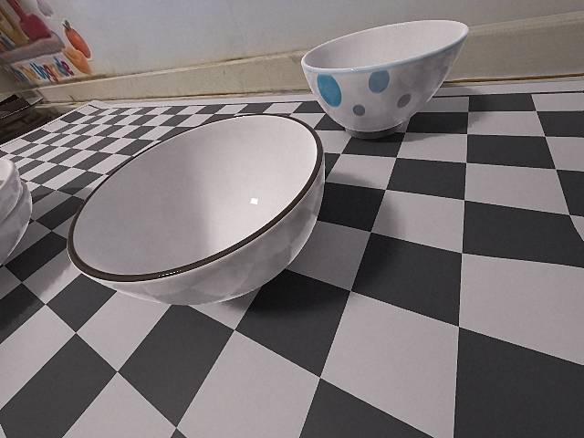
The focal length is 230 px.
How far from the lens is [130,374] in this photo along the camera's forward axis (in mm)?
108

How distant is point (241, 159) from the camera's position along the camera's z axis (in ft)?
0.502

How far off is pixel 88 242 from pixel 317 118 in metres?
0.233

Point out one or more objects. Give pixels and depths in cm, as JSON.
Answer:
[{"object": "white bowl", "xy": [197, 234], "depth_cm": 14.5}, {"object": "pan support", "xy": [19, 117], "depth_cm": 50.9}]

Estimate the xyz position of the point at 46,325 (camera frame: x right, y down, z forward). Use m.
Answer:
(-0.147, 0.064, 0.138)

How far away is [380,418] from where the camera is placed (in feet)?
0.253

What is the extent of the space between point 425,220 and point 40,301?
25.1cm

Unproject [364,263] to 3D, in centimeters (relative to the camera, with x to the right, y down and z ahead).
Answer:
(3.9, 2.4, 12.2)

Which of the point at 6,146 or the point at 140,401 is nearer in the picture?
the point at 140,401

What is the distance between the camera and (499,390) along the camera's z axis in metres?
0.076

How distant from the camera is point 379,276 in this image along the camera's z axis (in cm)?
11.5

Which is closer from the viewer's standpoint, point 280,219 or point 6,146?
point 280,219

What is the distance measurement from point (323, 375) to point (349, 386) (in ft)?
0.034

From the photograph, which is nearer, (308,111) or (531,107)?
(531,107)

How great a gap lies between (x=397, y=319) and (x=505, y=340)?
1.43 inches

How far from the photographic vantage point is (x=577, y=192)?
12.5 centimetres

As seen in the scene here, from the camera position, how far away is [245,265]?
0.071 metres

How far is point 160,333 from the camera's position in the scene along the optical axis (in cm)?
11.9
